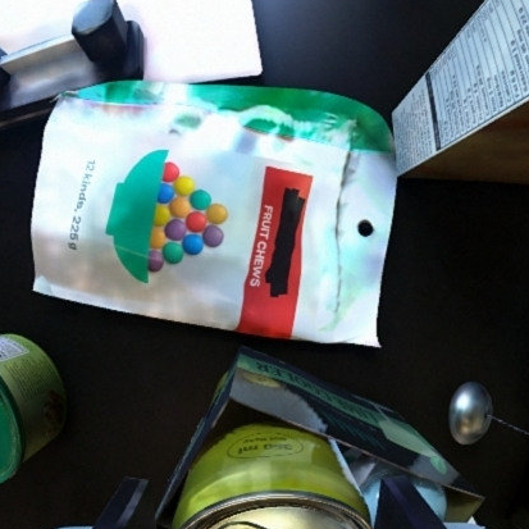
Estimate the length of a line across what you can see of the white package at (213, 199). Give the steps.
Physical size ≈ 14.3 cm
Endpoints: (201, 325), (225, 86)
Size in the image = √((225 - 201)² + (325 - 86)²) = 240 px
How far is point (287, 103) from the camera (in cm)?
21.5
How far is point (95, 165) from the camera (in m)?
0.18
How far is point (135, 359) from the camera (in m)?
0.22
